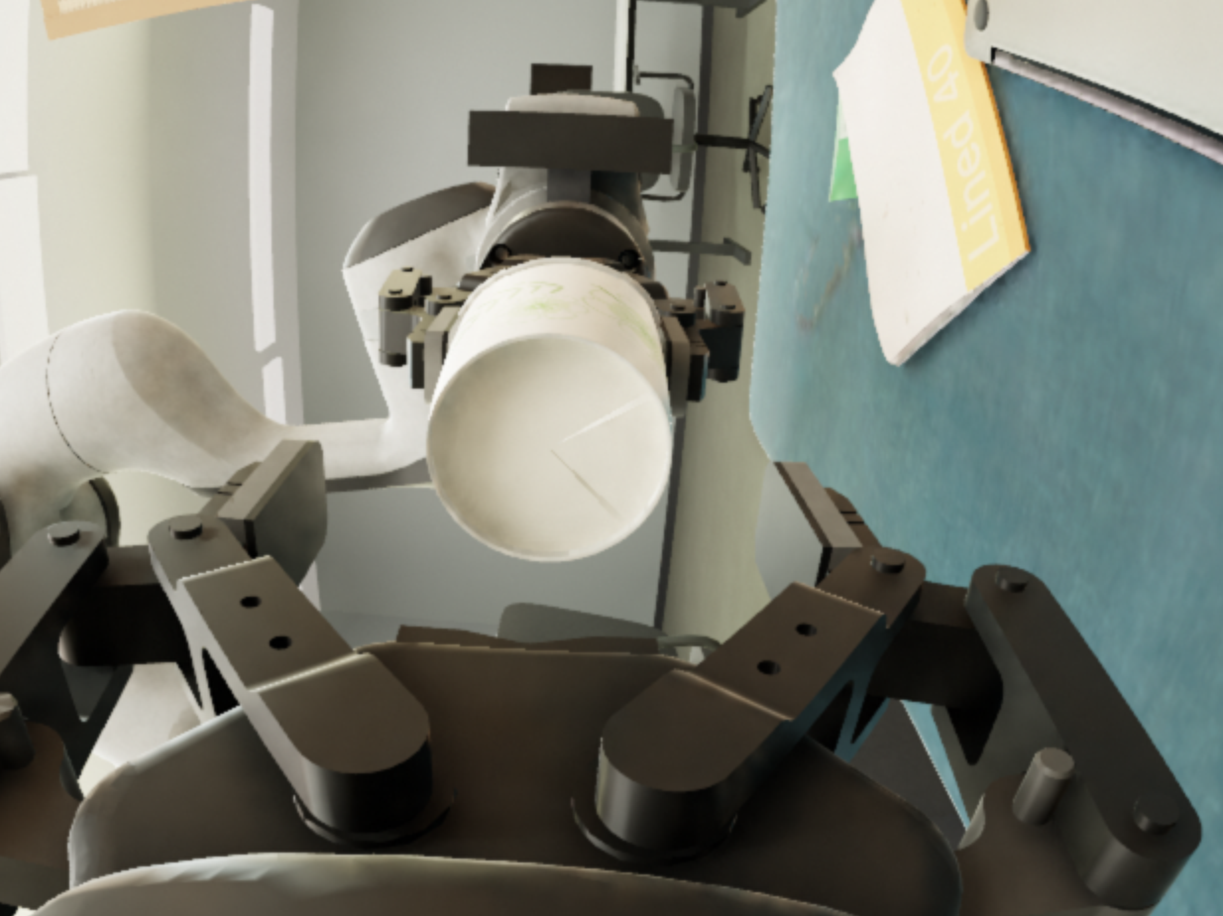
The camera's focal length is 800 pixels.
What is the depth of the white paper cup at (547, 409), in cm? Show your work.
Physical size ≈ 5.0 cm
Endpoints: (430, 409), (669, 409)
Size in pixels = 669 − 430 = 239 px
Depth = focal length × physical size / size in pixels = 800 × 5.0 / 239 = 16.7 cm
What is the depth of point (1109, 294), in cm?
24.0
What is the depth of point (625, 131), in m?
0.339
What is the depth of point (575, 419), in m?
0.171
